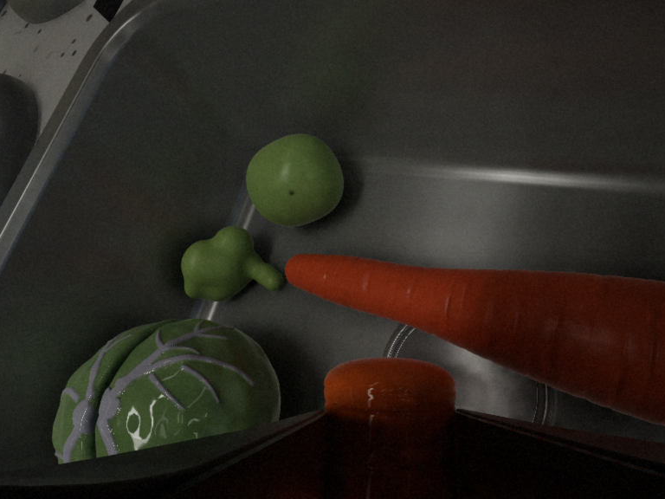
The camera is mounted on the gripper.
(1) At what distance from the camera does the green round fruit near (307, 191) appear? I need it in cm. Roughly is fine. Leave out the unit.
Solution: 13
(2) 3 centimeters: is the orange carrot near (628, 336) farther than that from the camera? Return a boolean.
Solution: true
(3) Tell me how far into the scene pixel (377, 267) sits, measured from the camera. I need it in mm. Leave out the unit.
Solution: 106
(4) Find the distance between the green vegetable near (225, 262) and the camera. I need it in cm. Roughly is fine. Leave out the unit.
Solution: 14
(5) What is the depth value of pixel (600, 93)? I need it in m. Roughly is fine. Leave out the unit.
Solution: 0.08
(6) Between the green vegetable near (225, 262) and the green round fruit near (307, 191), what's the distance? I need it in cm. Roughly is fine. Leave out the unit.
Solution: 4
